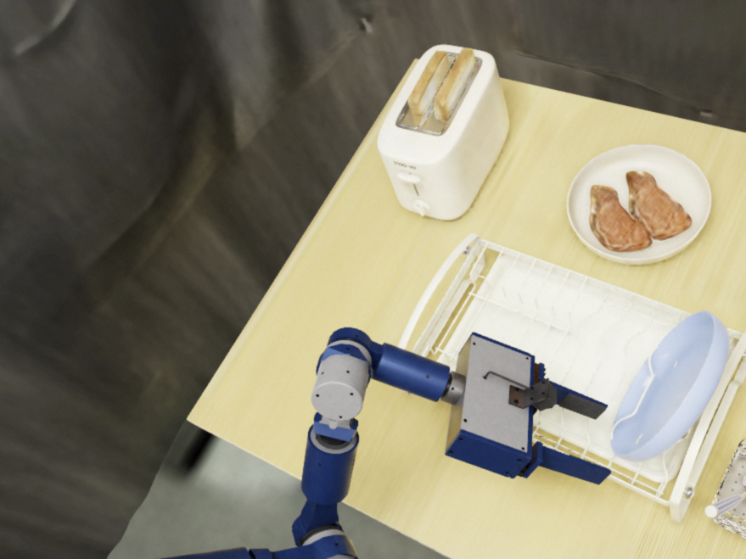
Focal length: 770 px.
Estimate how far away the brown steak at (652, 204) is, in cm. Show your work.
Physical size ~ 6.5 cm
Opposite edges: (635, 219), (666, 192)
Size in pixels = sqrt((666 - 635)**2 + (219 - 192)**2) = 41 px
Depth = focal length * physical size / size in pixels = 770 * 6.5 / 41 = 122.1 cm
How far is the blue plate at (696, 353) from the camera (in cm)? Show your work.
Physical size ~ 21.2 cm
Opposite edges: (638, 462), (713, 313)
Size in pixels = sqrt((713 - 638)**2 + (462 - 313)**2) = 167 px
Depth = focal length * physical size / size in pixels = 770 * 21.2 / 167 = 97.7 cm
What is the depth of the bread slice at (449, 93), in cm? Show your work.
Physical size ~ 12.2 cm
Opposite edges: (436, 118), (473, 49)
Size in pixels = sqrt((473 - 436)**2 + (118 - 49)**2) = 78 px
Depth = focal length * physical size / size in pixels = 770 * 12.2 / 78 = 120.4 cm
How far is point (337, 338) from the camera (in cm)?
83.5
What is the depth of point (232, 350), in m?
1.293
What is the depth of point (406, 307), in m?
1.243
